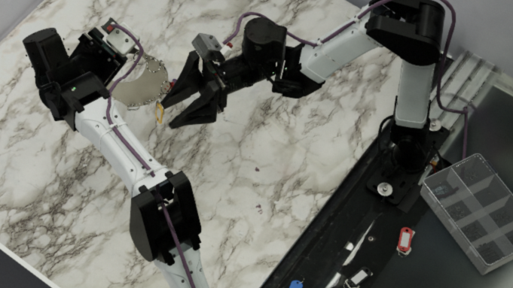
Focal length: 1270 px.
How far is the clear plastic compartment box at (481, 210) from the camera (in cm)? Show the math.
Actual size ≈ 13.6 cm
Edges: (451, 234), (509, 190)
Apparent size = √((509 − 451)² + (234 − 190)²) = 73 px
Distance = focal length × actual size ÷ apparent size = 1270 × 13.6 ÷ 73 = 236.6 cm
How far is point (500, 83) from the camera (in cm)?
250.8
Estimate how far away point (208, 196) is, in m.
2.336
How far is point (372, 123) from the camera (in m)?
2.442
